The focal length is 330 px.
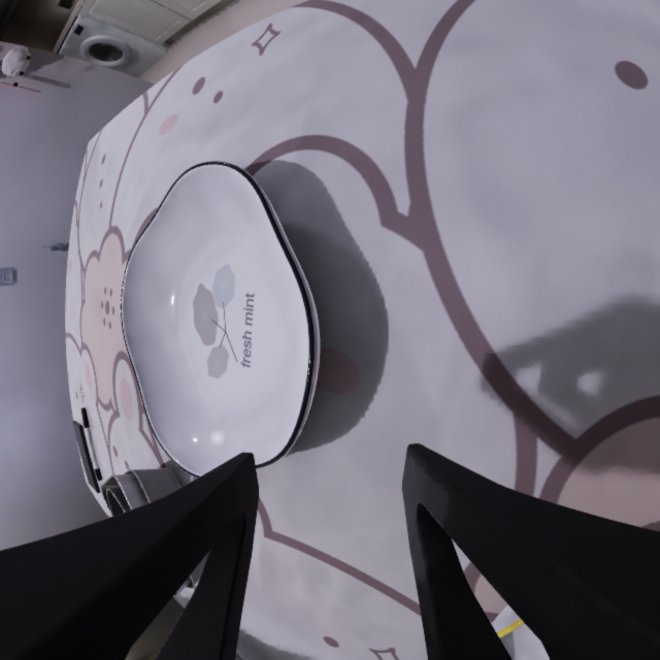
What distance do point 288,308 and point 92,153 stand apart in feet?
1.862

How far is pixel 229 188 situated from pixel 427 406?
6.44 inches

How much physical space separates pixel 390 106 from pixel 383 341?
0.125 m

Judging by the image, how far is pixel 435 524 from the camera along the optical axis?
5.8 cm

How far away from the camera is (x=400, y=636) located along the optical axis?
0.158 meters

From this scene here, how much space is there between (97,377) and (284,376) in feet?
1.278

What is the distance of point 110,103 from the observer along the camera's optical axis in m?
0.652

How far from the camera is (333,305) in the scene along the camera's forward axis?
171 mm

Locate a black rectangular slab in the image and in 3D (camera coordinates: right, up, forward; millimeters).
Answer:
[94, 482], at (-480, -310, 495)

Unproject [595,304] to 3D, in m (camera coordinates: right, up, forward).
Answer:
(0.109, 0.010, 0.103)

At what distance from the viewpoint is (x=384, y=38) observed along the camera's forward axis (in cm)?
13.9

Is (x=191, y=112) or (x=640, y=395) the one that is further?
(x=191, y=112)

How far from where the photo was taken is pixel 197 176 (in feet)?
0.585

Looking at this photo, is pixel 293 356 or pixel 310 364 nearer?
pixel 310 364

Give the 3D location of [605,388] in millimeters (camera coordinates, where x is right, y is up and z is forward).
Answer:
(116, -24, 101)

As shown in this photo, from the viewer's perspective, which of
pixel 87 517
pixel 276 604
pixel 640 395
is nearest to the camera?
pixel 640 395

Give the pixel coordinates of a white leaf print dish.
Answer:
[211,337]

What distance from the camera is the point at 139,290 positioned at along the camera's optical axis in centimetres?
24.0

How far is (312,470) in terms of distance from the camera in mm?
187
